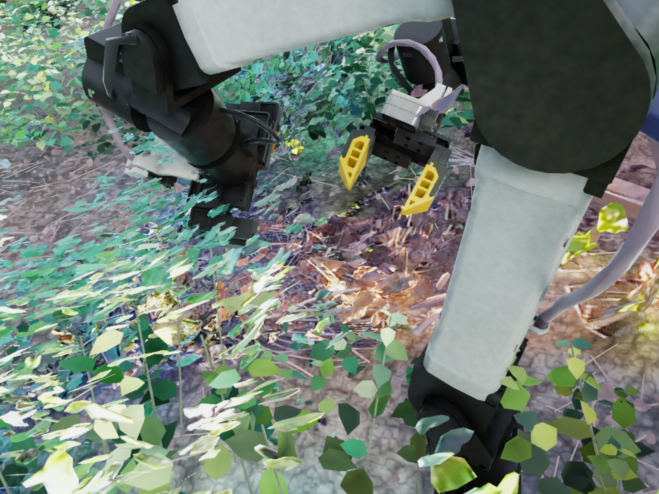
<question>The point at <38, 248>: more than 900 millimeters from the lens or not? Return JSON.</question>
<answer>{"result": false}</answer>
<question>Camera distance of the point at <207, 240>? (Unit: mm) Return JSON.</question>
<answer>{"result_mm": 393}</answer>
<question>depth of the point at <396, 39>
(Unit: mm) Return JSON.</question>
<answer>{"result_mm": 609}</answer>
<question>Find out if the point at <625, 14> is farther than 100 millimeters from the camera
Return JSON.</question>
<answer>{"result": true}</answer>
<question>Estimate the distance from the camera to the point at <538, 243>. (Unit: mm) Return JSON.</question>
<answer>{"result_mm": 268}</answer>
